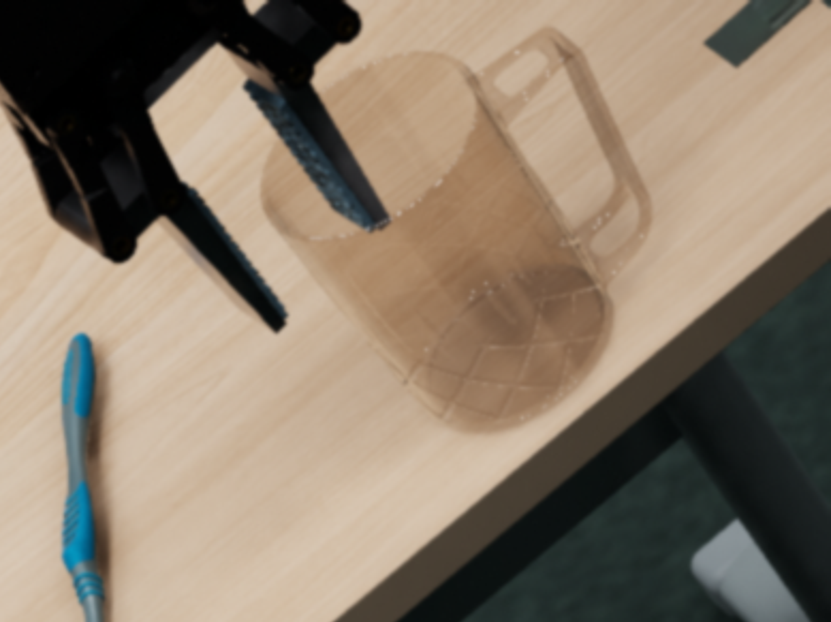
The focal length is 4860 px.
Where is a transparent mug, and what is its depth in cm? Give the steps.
Position in the image: (426, 137)
Opposite edges: (368, 62), (599, 361)
Apparent span = √((599 − 368)² + (361 − 62)²) = 378 px
True span ≈ 11.9 cm
Distance from the camera = focal length × true span / apparent span = 4860 × 11.9 / 378 = 153.0 cm
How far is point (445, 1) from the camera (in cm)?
168.9
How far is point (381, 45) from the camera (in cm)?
169.2
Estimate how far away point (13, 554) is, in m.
1.620
